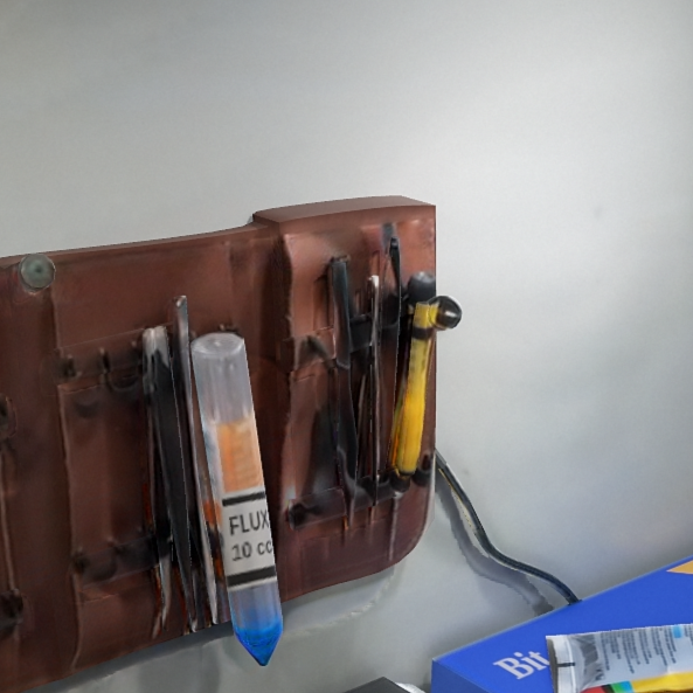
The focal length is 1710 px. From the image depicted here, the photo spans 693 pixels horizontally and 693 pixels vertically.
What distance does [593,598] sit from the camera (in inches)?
30.44

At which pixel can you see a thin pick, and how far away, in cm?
(375,369), 63.4 cm

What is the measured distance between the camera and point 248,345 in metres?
0.614

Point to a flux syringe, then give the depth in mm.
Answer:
(240, 497), 595 mm

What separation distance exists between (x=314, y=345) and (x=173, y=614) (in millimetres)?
111

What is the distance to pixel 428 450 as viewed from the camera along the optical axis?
2.208ft

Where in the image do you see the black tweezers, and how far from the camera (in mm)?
(165, 457), 587 mm

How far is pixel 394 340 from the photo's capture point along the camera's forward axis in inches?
24.86

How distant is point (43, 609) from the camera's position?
1.910 feet

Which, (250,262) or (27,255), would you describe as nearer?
(27,255)

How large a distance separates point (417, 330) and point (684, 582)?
0.231m

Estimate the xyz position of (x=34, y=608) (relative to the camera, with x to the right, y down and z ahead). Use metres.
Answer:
(-0.106, 0.089, 0.582)

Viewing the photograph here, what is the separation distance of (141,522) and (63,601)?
39 millimetres

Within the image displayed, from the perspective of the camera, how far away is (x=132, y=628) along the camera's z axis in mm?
614

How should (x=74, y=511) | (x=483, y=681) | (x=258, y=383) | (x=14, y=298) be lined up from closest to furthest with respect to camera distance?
(x=14, y=298), (x=74, y=511), (x=258, y=383), (x=483, y=681)

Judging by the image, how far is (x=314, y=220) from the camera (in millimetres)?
605

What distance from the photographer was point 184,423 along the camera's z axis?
589 mm

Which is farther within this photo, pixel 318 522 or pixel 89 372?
pixel 318 522

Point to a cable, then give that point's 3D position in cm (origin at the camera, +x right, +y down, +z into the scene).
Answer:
(457, 487), at (4.6, 5.8, 70.6)

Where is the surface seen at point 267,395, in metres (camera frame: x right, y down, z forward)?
(-0.029, 0.018, 0.624)

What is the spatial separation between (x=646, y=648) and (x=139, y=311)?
0.268m
